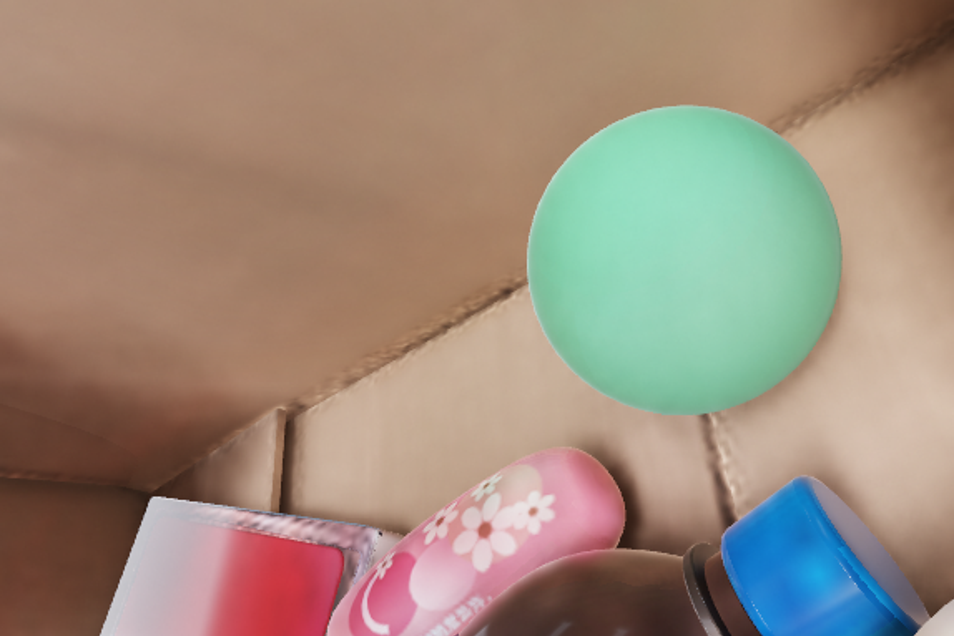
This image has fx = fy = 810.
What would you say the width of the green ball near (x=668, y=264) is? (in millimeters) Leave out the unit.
58
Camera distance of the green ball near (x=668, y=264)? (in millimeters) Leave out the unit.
137
